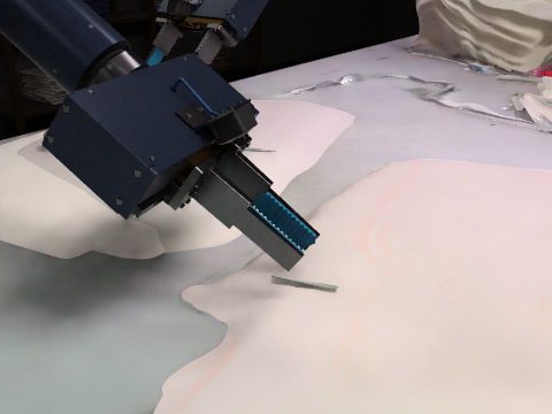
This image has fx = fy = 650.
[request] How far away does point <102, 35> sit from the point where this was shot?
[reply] 44 centimeters
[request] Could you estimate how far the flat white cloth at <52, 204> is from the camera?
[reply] 63 centimeters
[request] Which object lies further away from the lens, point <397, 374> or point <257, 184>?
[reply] point <257, 184>
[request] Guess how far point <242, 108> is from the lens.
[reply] 43 centimeters
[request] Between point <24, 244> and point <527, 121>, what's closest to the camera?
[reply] point <24, 244>
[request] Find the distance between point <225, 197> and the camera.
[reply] 44 centimeters
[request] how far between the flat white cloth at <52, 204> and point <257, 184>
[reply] 27 centimeters
